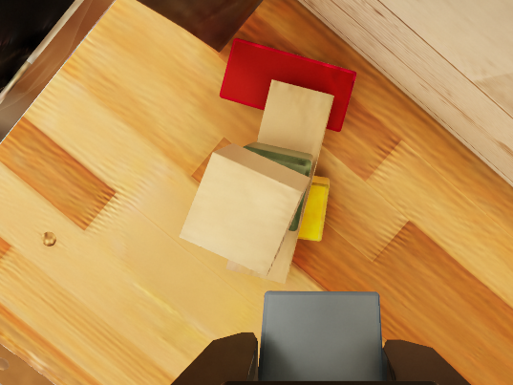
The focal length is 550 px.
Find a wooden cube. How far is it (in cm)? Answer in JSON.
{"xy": [232, 224], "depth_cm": 16.5}
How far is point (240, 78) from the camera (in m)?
0.255
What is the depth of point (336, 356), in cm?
12.8
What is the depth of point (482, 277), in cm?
29.5
